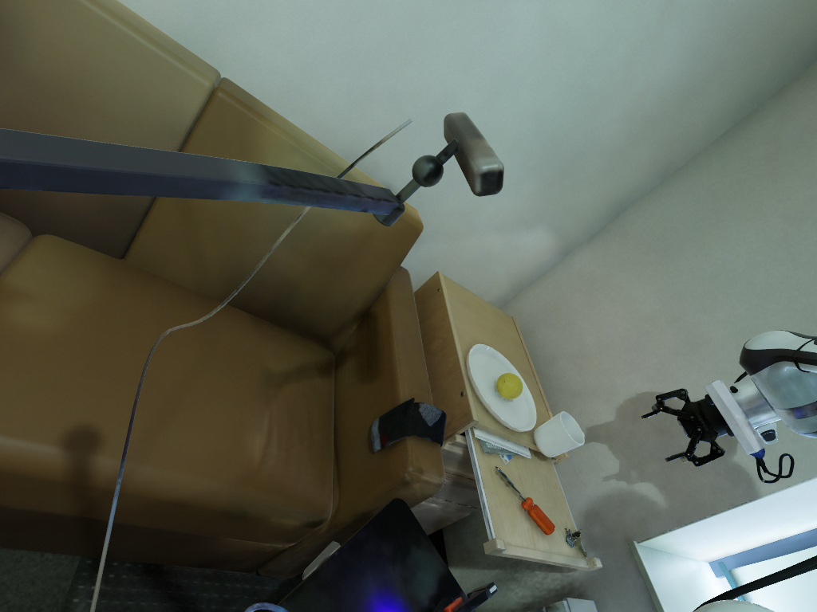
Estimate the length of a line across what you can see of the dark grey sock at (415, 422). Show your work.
Real size ≈ 16.3 cm
Edges: (371, 426), (446, 420)
Apparent size = √((446 - 371)² + (426 - 420)²) = 75 px
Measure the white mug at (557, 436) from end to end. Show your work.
Real size ≈ 12.8 cm
Edges: (539, 449), (578, 424)
Apparent size = √((578 - 539)² + (449 - 424)²) = 46 px
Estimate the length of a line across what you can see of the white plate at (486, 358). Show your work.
Real size ≈ 26.3 cm
Edges: (473, 346), (528, 430)
Apparent size = √((528 - 473)² + (430 - 346)²) = 100 px
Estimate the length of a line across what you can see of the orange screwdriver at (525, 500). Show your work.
Real size ≈ 19.0 cm
Edges: (495, 466), (552, 532)
Apparent size = √((552 - 495)² + (532 - 466)²) = 87 px
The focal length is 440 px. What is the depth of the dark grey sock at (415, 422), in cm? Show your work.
Distance = focal length × real size / apparent size = 440 × 16.3 / 75 = 95.6 cm
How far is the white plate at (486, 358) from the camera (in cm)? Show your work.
Distance = focal length × real size / apparent size = 440 × 26.3 / 100 = 115.7 cm
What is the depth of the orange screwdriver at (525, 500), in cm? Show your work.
Distance = focal length × real size / apparent size = 440 × 19.0 / 87 = 96.1 cm
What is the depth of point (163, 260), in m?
1.024
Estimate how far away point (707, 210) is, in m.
1.334
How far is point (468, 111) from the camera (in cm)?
125.9
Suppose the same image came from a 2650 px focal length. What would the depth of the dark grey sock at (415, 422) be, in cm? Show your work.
Distance = focal length × real size / apparent size = 2650 × 16.3 / 75 = 575.9 cm
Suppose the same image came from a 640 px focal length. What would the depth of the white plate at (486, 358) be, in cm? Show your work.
Distance = focal length × real size / apparent size = 640 × 26.3 / 100 = 168.3 cm
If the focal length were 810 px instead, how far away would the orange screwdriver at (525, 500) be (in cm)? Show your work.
Distance = focal length × real size / apparent size = 810 × 19.0 / 87 = 176.9 cm
